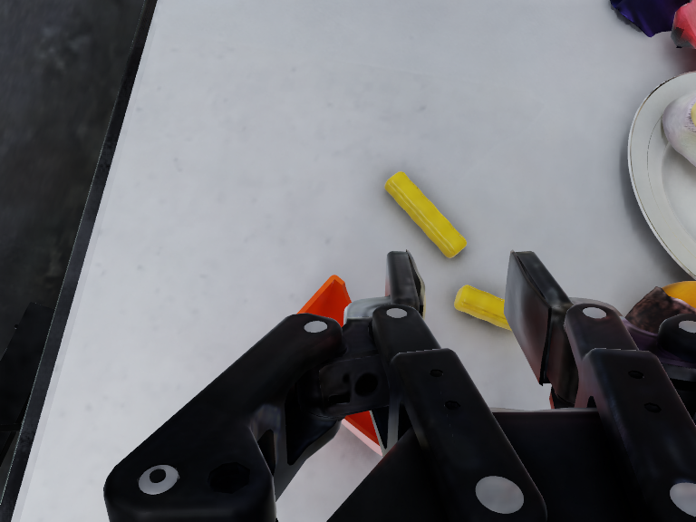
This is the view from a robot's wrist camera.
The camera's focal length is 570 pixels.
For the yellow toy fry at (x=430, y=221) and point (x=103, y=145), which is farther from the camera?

point (x=103, y=145)

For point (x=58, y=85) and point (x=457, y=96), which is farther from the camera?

point (x=58, y=85)

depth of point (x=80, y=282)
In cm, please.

26.5

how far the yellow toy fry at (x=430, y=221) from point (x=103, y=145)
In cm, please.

20.8

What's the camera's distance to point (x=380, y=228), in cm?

30.0

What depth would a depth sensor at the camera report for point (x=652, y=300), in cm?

28.2

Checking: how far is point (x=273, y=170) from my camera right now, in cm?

30.0

